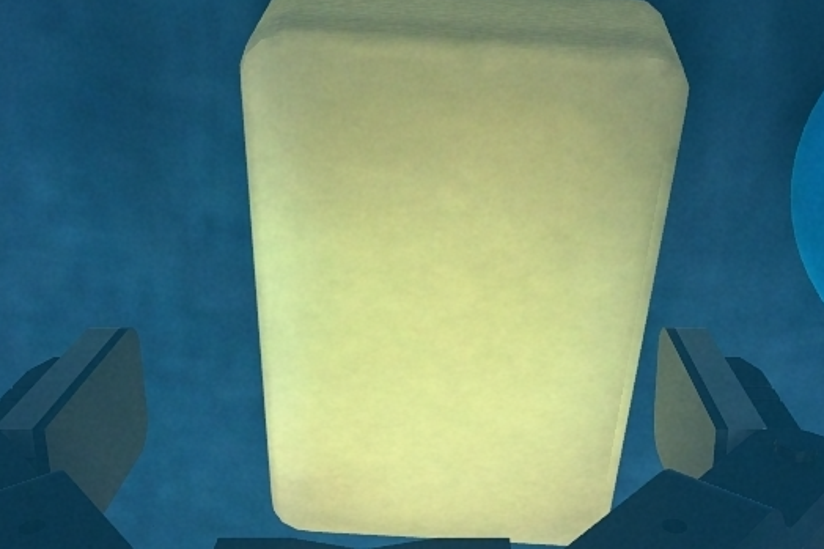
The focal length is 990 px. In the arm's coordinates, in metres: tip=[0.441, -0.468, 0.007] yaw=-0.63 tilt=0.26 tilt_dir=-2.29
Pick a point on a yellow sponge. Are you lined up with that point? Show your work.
Yellow sponge: at (389, 285)
Where the gripper would land: (406, 332)
Error right in the picture ≈ -0.003 m
Error up in the picture ≈ 0.010 m
Picture right, in the arm's axes = (cos(yaw), sin(yaw)) = (cos(-0.63), sin(-0.63)) = (0.808, -0.589)
Picture up, in the arm's axes = (-sin(yaw), cos(yaw)) = (0.589, 0.808)
Move = error right × picture right + error up × picture up = -0.003 × (0.808, -0.589) + 0.010 × (0.589, 0.808) = (0.003, 0.010) m
New position = tip + move = (0.441, -0.468) + (0.003, 0.010) = (0.444, -0.458) m
Length of the move = √(0.003² + 0.010²) = 0.010 m
Lined up (within 0.02 m)? 0.010 < 0.02, so yes
